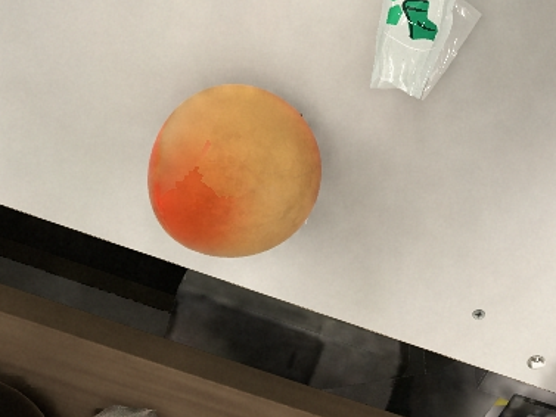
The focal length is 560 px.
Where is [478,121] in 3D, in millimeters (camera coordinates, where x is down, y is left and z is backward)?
(-40, -92, -251)

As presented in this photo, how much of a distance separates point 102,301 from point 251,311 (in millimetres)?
600

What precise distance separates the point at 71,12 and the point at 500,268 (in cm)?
24.2

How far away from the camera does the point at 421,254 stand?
291mm

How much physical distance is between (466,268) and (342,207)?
0.075m

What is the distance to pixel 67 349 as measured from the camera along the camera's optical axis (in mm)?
485

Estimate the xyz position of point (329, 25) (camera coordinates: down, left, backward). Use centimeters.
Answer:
(-7.9, -2.3, -24.2)

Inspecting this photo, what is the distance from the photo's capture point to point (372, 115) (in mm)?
258

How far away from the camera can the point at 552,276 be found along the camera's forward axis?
284 millimetres

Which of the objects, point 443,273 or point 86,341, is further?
point 86,341

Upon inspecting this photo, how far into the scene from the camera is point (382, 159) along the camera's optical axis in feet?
0.881

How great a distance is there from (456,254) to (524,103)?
0.086 m

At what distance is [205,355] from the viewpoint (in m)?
0.497

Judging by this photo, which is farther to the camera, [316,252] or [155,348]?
[155,348]

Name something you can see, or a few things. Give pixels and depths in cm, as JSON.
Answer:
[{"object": "peach", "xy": [205, 184], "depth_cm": 20.5}, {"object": "clear plastic bag", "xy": [419, 11], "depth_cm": 20.9}]

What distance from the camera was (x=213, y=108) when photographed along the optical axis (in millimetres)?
218

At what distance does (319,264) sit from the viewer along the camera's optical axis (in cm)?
30.5

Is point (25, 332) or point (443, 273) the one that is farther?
point (25, 332)
